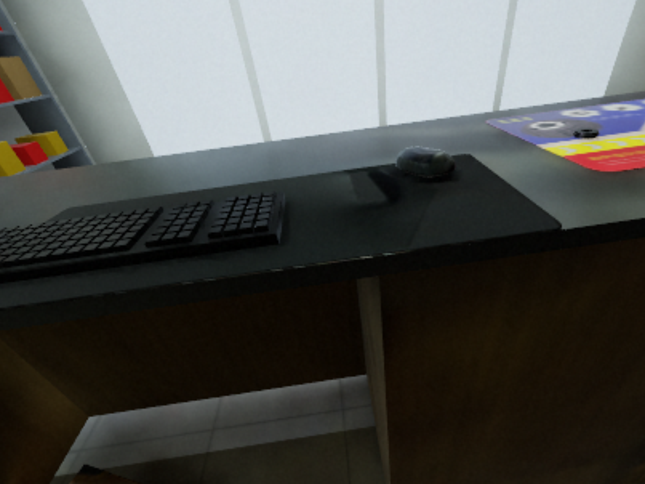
Query: Is the keyboard at <60, 244> more than 82 centimetres from where the picture was taken? Reply YES or NO.
Result: NO
Query: From the camera's point of view, is point <132, 377> or point <317, 172> farther away?
Result: point <132, 377>
Query: depth check: point <188, 167> vs point <490, 406>, which is farther
Result: point <188, 167>
